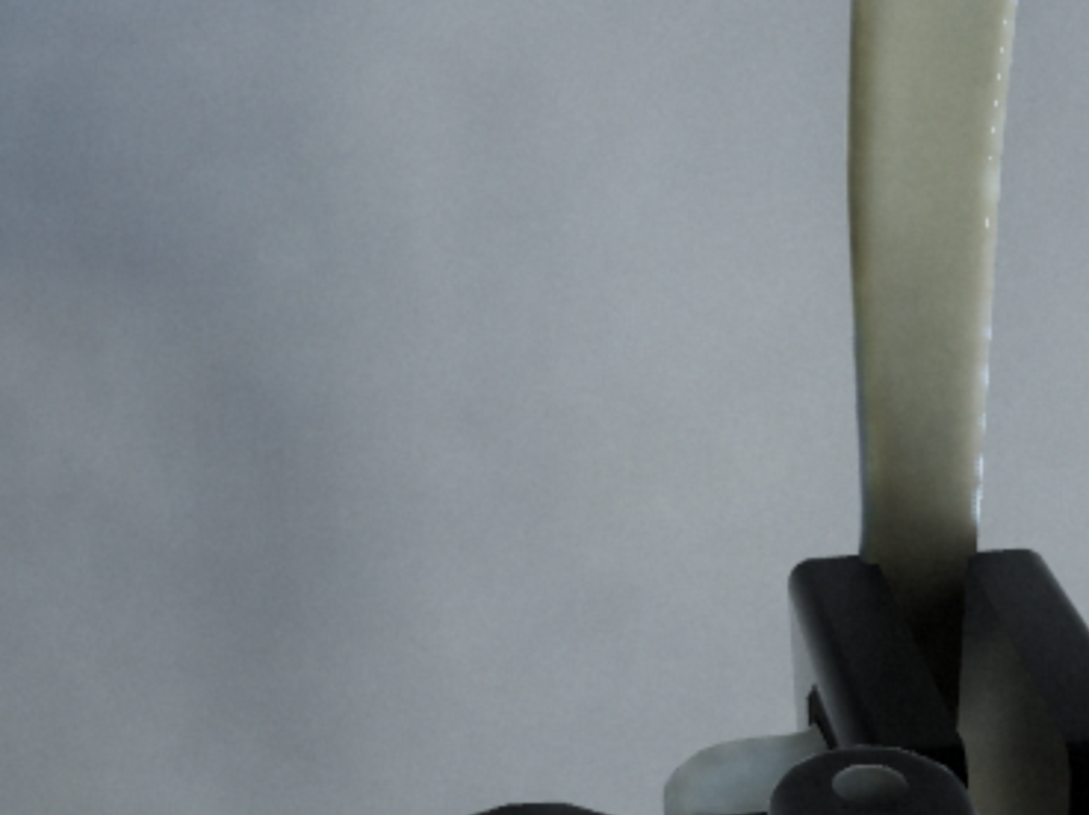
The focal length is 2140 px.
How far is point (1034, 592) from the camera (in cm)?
15.7
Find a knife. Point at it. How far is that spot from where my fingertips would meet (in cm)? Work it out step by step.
Where the fingertips would meet: pixel (908, 672), depth: about 17.1 cm
Knife: pixel (922, 441), depth: about 15.9 cm
Ahead = object depth - fingertip depth = 15.9 - 17.1 = -1.2 cm
Right of the fingertips: about -0.1 cm
Down from the fingertips: about -1.8 cm
Total distance = sqrt(ahead^2 + right^2 + down^2) = sqrt((-1.2)^2 + (-0.1)^2 + (-1.8)^2) = 2.2 cm
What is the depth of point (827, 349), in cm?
24.5
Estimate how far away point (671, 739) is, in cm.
27.0
